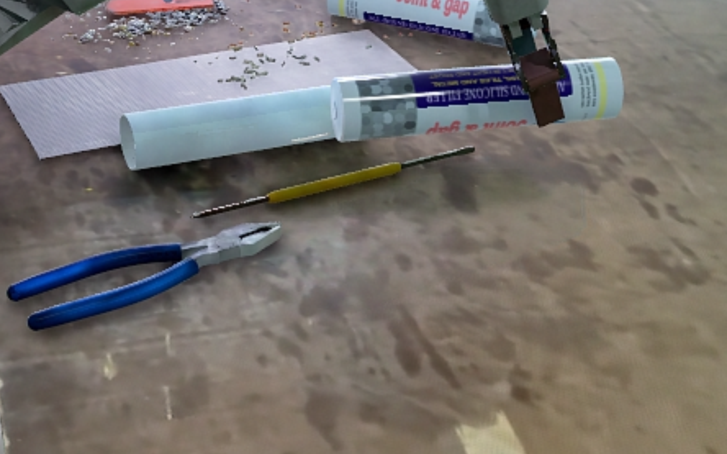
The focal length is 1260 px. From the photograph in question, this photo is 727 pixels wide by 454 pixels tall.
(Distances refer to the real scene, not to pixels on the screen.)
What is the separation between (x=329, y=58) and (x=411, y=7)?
0.382ft

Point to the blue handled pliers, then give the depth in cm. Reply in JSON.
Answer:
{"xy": [41, 282], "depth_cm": 90.5}

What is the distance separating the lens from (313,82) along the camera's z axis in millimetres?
1224

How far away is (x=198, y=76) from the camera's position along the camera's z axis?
1.218 m

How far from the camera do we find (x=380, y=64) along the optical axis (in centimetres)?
126.9

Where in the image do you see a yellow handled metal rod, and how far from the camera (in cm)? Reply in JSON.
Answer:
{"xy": [323, 187], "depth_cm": 105.3}

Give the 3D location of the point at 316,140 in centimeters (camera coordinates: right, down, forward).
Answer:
(-4.1, -7.7, 112.0)

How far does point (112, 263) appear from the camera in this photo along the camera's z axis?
3.065 feet

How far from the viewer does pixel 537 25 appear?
84.7 cm

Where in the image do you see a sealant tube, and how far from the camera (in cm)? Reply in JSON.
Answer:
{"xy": [383, 5], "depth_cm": 133.3}

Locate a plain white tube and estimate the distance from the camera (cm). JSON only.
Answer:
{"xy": [166, 135], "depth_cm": 104.7}

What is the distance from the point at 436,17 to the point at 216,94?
0.269 metres

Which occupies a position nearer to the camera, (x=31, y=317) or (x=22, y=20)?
(x=22, y=20)

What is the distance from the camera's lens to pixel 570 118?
3.108 ft

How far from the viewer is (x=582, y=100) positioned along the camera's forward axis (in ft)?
3.071

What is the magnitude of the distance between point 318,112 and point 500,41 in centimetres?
29.8

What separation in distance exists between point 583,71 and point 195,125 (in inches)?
12.97

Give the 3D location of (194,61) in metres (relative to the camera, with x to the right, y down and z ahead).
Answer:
(-0.165, -0.162, 1.241)

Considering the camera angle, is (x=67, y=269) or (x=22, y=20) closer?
(x=22, y=20)

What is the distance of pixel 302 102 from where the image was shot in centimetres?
109.8
